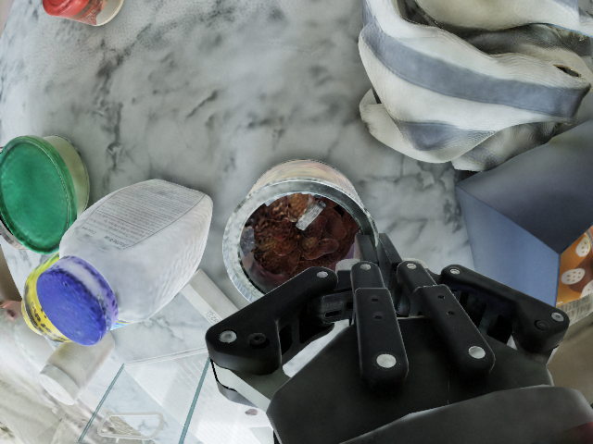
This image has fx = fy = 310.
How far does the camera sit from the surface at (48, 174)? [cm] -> 15.1
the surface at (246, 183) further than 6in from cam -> yes
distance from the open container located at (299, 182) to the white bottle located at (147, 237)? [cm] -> 8.1
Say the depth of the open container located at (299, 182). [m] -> 0.151
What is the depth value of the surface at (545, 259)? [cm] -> 11.0
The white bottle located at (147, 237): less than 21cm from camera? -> yes
